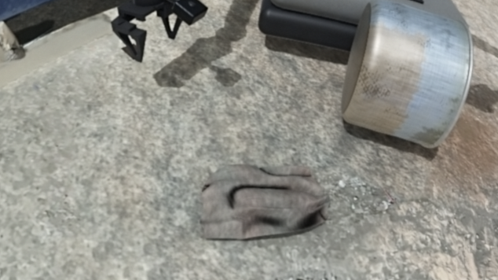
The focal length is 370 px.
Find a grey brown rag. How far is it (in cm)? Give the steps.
Position in the image: (232, 197)
Endpoints: (202, 201), (330, 201)
Span in pixels = 330 − 202 = 128 px
Real span ≈ 20.1 cm
Distance = focal length × real span / span in pixels = 370 × 20.1 / 128 = 58.1 cm
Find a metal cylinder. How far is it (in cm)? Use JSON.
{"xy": [430, 63], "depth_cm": 50.8}
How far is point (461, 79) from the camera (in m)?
0.50
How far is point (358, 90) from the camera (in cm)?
55.4
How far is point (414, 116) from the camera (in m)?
0.55
